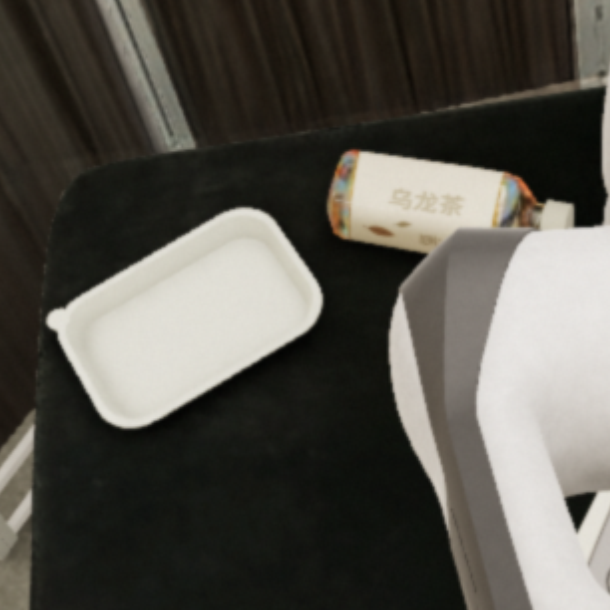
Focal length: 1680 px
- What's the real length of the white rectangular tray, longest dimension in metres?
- About 0.19 m.
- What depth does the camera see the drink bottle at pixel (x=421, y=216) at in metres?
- About 1.27 m.
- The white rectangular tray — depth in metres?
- About 1.31 m.
